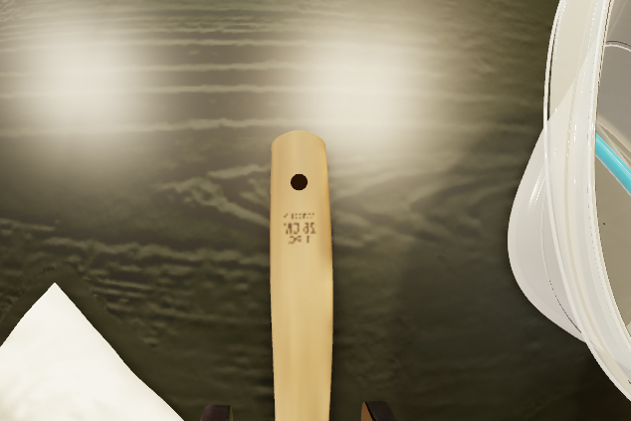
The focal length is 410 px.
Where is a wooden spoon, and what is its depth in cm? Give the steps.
Pixel: (289, 241)
Edge pixels: (272, 347), (332, 345)
Size in pixels = √((332 - 272)² + (347 - 345)²) = 60 px
Physical size ≈ 2.1 cm
Distance from the camera = focal length · physical size / size in pixels = 410 · 2.1 / 60 = 14.3 cm
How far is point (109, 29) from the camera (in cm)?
17.2
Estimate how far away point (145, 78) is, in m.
0.166
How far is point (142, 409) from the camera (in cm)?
13.4
